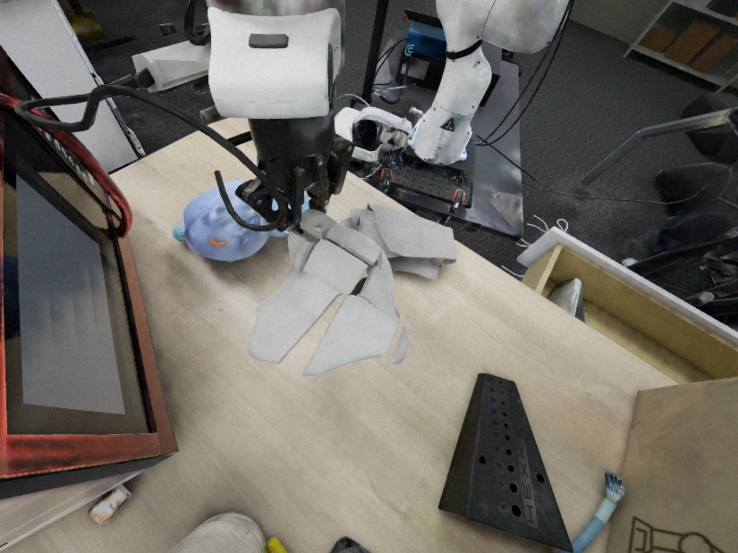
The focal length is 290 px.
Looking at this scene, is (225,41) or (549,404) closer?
(225,41)

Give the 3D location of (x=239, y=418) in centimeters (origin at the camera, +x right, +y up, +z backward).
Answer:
(-18.5, -19.9, -38.8)

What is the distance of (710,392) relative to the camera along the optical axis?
0.440 meters

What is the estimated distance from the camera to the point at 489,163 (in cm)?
99.3

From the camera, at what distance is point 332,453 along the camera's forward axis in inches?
15.52

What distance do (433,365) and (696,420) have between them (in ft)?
1.098

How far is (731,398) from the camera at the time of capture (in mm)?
414

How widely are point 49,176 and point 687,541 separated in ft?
2.689

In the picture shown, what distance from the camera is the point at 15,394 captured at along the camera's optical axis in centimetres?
16.0

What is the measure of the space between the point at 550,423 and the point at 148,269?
703 mm

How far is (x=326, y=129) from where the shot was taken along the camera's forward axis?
23.2 cm

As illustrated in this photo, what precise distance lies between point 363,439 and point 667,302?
78.3 cm

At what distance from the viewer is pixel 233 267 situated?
0.497m

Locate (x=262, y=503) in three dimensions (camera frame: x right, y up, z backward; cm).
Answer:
(-13.7, -28.5, -35.1)

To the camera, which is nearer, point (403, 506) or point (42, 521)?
point (42, 521)

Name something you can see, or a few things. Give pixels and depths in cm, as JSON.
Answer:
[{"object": "headset", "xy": [348, 125], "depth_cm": 80.6}, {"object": "dark blue box", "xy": [429, 42], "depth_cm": 101.4}, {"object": "light grey cloth", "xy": [352, 330], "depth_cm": 27.9}]

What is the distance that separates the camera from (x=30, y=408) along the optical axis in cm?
16.6

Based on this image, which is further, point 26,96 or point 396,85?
point 396,85
